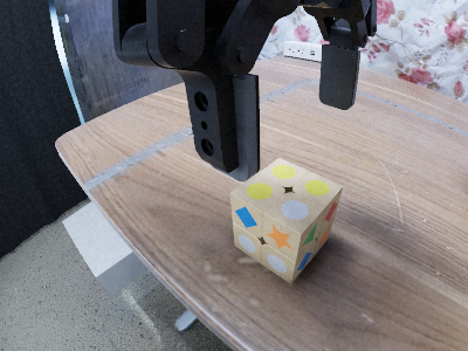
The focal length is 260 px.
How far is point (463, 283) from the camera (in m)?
0.133
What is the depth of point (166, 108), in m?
0.399
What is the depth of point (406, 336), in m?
0.117
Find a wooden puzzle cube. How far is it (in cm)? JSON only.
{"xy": [282, 200], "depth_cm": 14.2}
